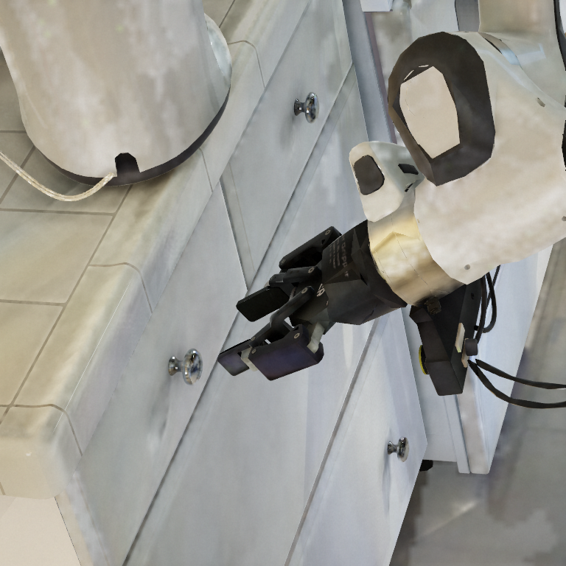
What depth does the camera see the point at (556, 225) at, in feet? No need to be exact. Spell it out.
four feet

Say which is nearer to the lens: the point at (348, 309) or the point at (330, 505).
the point at (348, 309)

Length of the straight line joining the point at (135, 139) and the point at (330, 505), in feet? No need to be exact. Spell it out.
two feet

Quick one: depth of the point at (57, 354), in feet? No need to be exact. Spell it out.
four feet

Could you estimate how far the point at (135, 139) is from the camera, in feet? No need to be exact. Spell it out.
five feet

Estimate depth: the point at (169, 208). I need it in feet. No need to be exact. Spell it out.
five feet

